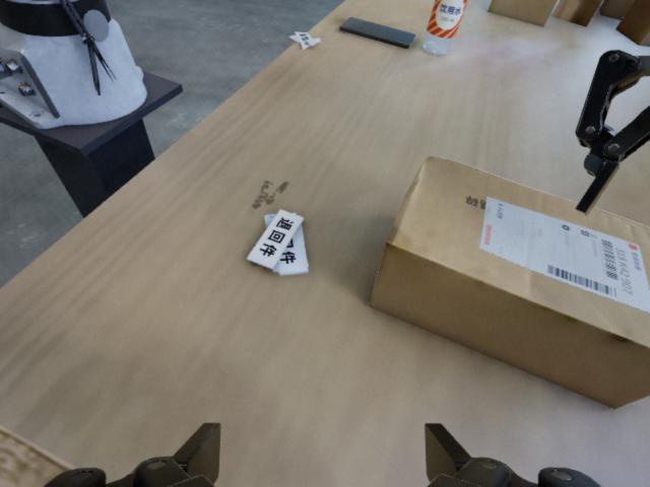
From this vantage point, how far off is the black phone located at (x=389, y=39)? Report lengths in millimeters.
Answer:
about 782 millimetres
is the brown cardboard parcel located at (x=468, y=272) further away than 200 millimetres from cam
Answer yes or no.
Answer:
yes
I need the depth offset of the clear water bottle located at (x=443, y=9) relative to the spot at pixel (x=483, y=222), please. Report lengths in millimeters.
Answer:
about 401 millimetres
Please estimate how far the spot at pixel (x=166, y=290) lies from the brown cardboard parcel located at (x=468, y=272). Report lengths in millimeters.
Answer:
about 276 millimetres
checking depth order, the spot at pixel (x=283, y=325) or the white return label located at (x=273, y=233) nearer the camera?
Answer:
the spot at pixel (x=283, y=325)
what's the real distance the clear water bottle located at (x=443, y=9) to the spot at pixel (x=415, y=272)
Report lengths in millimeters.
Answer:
about 655 millimetres
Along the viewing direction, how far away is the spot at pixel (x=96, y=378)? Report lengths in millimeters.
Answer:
about 291 millimetres
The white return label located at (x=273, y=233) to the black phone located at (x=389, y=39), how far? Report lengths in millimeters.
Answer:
about 616 millimetres
